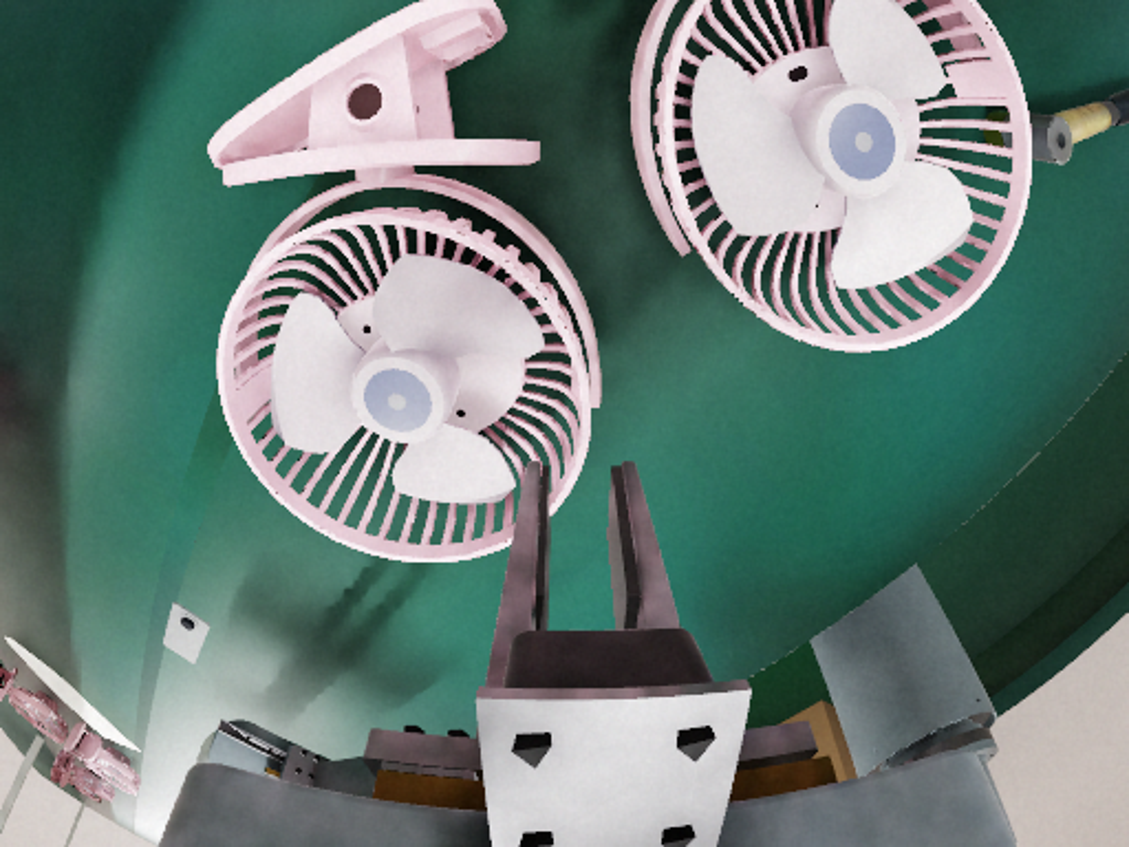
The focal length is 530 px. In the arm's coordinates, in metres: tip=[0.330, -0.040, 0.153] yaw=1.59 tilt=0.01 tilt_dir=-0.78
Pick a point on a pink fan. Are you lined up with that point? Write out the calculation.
Pink fan: at (479, 336)
Going straight down, the gripper lands at: (577, 394)
Gap right in the picture ≈ -0.039 m
Gap up in the picture ≈ 0.027 m
Picture right, in the arm's axes = (cos(yaw), sin(yaw)) = (cos(1.59), sin(1.59)) = (-0.019, 1.000)
Picture up, in the arm's axes = (-sin(yaw), cos(yaw)) = (-1.000, -0.019)
Move = gap right × picture right + gap up × picture up = -0.039 × (-0.019, 1.000) + 0.027 × (-1.000, -0.019) = (-0.026, -0.040) m
New position = tip + move = (0.330, -0.040) + (-0.026, -0.040) = (0.304, -0.080) m
Distance to move = √((-0.026)² + (-0.040)²) = 0.048 m
Lined up (within 0.02 m)? 0.048 ≥ 0.02, so no
